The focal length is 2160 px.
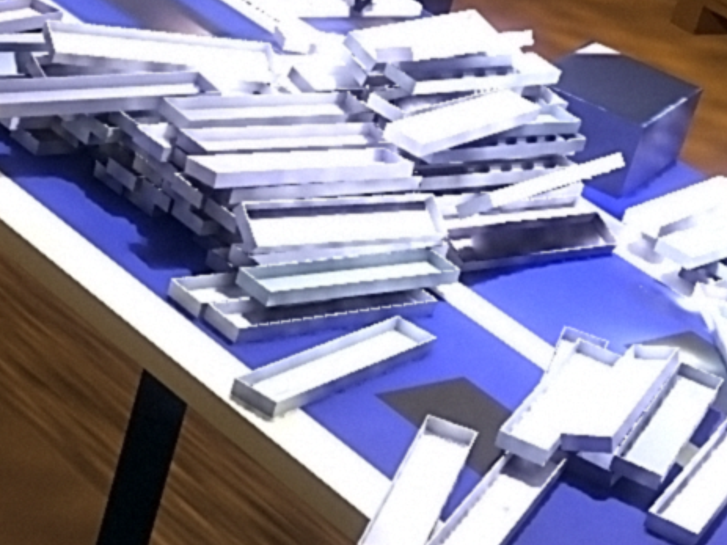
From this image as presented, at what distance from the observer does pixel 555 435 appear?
224.4cm

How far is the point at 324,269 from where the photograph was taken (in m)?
2.46

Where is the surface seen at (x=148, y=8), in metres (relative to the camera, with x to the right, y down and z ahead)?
(-0.315, -0.387, 3.203)

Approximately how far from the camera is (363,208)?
252.9 cm

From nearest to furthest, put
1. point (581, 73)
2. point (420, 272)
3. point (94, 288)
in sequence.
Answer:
point (94, 288) → point (420, 272) → point (581, 73)

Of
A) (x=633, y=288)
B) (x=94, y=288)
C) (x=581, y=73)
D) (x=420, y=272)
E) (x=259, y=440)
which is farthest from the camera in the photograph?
(x=581, y=73)

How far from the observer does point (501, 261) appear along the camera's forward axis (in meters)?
2.67

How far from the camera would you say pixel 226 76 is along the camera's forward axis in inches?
107.57

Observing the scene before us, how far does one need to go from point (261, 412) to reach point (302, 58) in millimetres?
913

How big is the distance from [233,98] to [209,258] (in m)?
0.27

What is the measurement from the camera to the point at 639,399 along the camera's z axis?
7.528 ft

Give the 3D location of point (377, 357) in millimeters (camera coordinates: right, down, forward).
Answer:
(15, 92, 2344)

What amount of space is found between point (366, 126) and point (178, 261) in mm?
371

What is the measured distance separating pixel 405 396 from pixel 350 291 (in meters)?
0.19

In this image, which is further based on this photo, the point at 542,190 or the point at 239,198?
the point at 542,190

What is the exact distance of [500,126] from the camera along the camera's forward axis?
2.74 m

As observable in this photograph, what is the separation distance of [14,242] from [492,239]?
2.046ft

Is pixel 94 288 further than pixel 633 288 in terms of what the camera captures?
No

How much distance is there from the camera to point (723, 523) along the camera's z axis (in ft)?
7.26

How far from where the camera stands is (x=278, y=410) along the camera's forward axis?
7.089 feet

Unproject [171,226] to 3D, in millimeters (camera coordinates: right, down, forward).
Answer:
(-220, -52, 2513)

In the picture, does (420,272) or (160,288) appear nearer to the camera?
(160,288)

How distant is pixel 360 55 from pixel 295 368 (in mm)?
591
